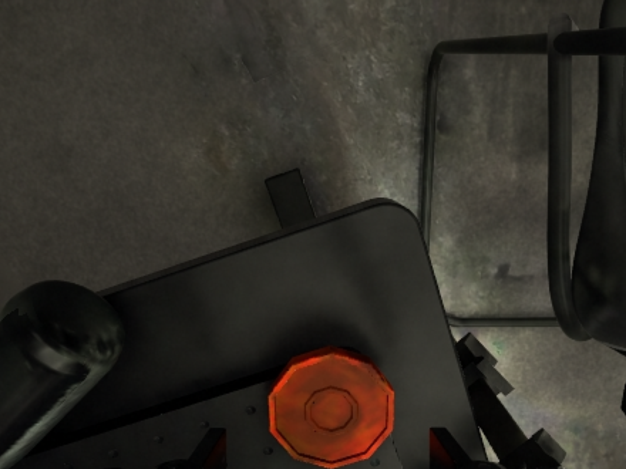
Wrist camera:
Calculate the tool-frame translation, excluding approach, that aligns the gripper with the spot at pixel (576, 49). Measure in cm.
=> 23.9 centimetres right / 28.8 centimetres up.
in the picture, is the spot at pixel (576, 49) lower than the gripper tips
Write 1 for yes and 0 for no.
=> 0.
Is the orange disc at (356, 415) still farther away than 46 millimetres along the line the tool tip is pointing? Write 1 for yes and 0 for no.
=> 0
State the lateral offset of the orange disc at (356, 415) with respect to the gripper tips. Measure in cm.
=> 1.4 centimetres right.
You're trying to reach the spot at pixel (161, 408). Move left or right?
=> Left.
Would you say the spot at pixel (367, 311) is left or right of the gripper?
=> Right.
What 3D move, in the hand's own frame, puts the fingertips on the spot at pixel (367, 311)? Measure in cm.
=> 2.1 centimetres right / 5.5 centimetres up / 2.7 centimetres forward.
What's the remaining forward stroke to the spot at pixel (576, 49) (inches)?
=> 8.1 inches.
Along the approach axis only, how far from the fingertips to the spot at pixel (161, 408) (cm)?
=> 3.3 centimetres.
